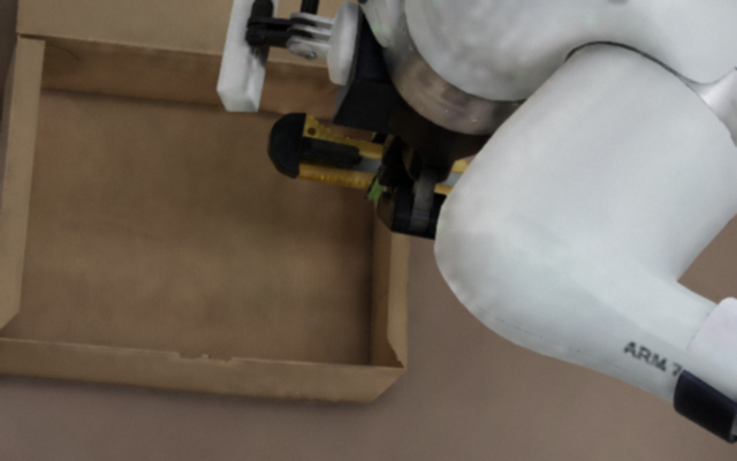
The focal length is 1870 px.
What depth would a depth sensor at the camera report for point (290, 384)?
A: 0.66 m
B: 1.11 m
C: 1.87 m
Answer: B: 1.11 m
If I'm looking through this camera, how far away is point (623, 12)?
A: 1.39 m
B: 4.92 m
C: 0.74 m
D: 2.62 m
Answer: C: 0.74 m
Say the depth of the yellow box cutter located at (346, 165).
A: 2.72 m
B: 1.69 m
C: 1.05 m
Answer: C: 1.05 m
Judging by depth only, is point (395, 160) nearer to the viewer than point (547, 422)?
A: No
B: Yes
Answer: B: Yes
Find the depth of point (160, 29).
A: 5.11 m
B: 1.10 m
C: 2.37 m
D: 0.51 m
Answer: B: 1.10 m
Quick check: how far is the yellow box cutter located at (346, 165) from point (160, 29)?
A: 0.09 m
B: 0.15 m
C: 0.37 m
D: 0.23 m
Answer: B: 0.15 m
